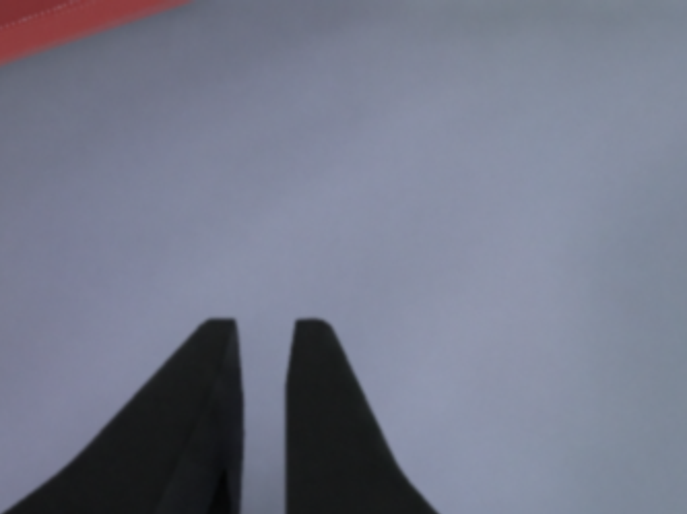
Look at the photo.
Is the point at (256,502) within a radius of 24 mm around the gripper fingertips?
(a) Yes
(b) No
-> b
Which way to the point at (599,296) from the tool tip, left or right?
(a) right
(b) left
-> a
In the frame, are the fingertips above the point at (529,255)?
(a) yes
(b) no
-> b
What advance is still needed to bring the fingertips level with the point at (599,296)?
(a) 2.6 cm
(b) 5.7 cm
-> b
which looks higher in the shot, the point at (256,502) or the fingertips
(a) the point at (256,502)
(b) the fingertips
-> b
